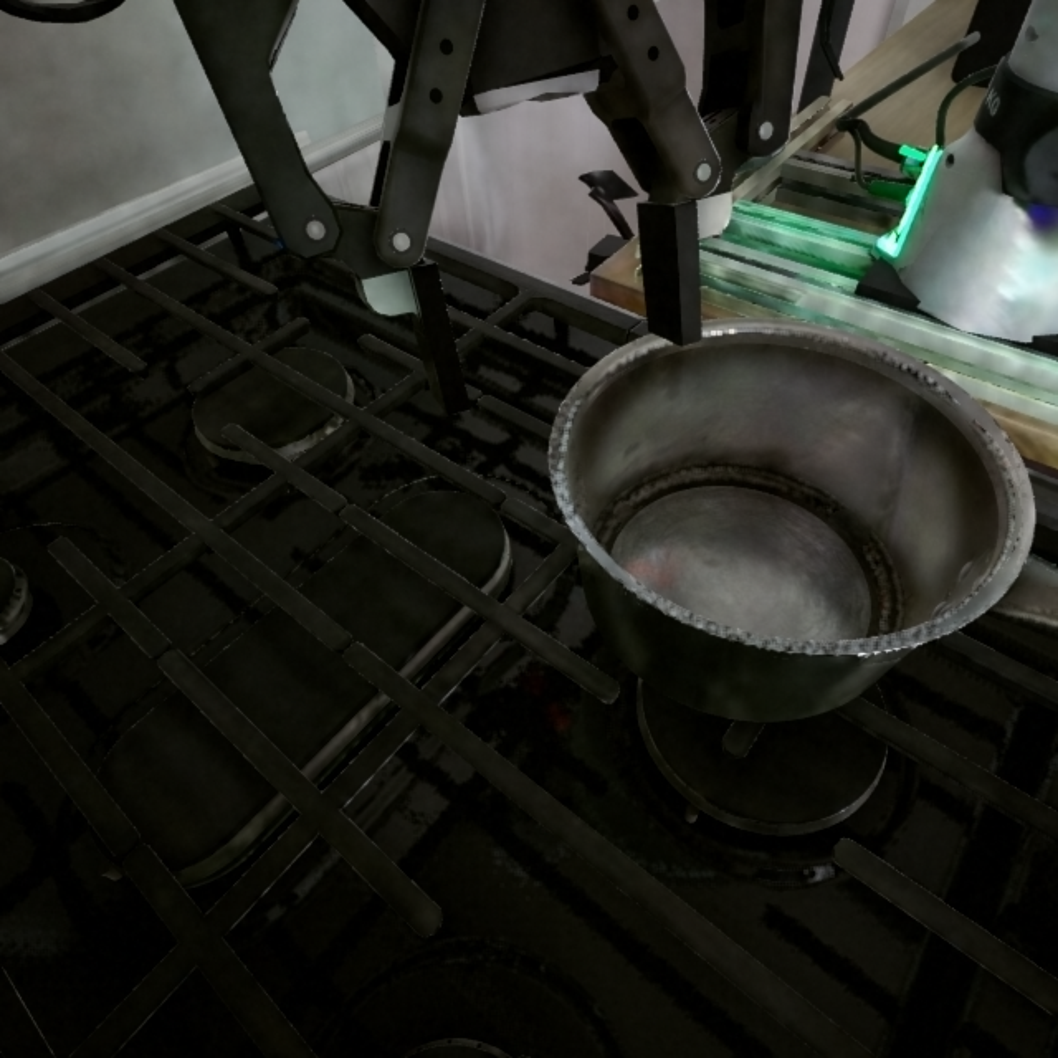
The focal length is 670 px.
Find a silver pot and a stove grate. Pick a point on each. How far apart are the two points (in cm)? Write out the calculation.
Silver pot: pixel (809, 567), depth ≈ 29.0 cm
Stove grate: pixel (233, 991), depth ≈ 20.9 cm
Gap across the image ≈ 24.7 cm
Depth gap = 29.0 − 20.9 = 8.1 cm
Total distance = √(gap across the image² + depth gap²) = √(24.7² + 8.1²) = 26.0 cm
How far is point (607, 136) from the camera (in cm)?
103.5
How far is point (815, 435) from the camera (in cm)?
29.6
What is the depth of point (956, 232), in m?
0.46
